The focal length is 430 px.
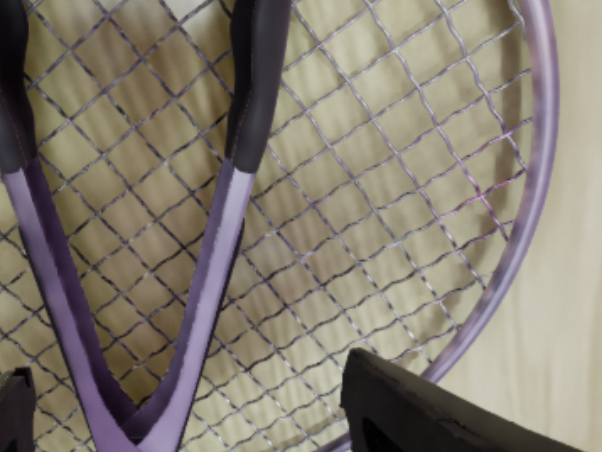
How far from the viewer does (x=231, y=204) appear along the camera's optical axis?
0.366ft

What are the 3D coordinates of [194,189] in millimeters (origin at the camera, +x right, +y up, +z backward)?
(-37, 12, -136)

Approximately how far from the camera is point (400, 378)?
0.278 ft

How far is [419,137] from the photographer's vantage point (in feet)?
0.49

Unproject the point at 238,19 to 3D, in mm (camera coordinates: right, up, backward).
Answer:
(-18, 55, -113)

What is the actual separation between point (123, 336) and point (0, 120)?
9.3 centimetres

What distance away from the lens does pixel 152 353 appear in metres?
0.15

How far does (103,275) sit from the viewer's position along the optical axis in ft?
0.45

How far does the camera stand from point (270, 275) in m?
0.16

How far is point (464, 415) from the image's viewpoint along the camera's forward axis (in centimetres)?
7.2

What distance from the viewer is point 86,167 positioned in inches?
4.71

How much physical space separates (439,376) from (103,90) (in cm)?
15.6

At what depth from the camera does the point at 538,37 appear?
0.460 ft

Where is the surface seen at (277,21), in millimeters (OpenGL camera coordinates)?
(-7, 43, -91)
